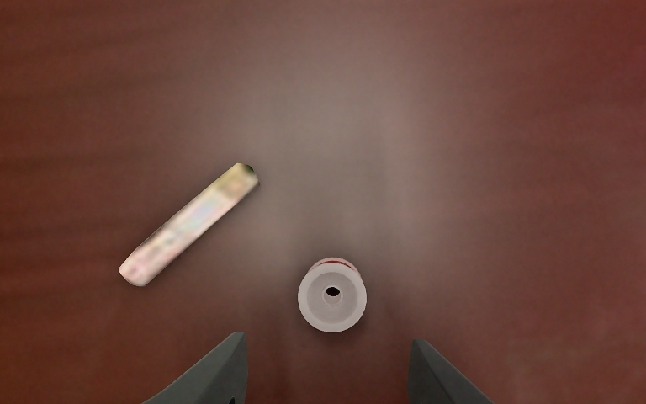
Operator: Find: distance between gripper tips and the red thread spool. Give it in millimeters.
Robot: 49
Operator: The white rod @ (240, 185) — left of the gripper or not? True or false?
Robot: true
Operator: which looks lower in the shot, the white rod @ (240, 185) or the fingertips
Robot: the fingertips
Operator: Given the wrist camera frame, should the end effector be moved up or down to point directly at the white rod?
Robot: up
